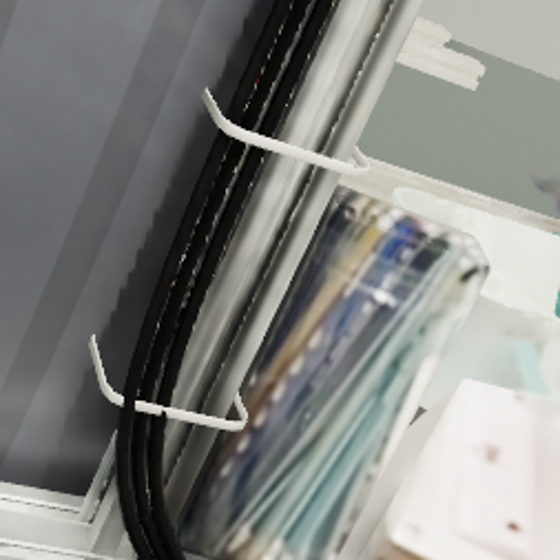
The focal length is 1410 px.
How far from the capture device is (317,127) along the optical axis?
0.517 metres

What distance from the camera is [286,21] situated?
1.596 feet

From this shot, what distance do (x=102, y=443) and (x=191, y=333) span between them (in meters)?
0.101

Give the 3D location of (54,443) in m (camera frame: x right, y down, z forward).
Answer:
(-0.096, 0.070, 0.601)

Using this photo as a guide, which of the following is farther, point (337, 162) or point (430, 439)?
point (430, 439)

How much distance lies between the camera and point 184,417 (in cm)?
54.3

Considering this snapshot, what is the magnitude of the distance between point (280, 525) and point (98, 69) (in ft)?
0.684

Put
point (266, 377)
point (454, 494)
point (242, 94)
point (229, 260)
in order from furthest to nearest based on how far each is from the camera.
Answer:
point (454, 494) > point (266, 377) > point (229, 260) > point (242, 94)

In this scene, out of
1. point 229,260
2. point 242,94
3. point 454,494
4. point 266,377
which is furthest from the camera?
point 454,494

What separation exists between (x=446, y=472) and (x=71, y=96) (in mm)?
250

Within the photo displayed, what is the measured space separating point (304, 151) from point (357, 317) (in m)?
0.082

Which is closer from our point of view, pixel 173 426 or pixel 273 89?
pixel 273 89

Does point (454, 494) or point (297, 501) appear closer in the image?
point (297, 501)

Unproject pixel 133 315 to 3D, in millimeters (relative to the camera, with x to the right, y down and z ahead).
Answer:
(-58, 14, 566)

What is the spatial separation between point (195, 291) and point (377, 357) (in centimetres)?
8.3

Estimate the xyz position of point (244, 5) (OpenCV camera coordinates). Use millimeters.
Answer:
(-12, -97, 502)

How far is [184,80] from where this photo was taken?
512 millimetres

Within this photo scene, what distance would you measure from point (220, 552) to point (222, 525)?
14mm

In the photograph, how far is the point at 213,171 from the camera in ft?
1.646

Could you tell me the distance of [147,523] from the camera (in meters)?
0.551

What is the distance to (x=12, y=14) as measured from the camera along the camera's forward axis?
485mm

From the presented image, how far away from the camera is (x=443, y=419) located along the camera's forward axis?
64.0cm

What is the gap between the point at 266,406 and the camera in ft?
1.853
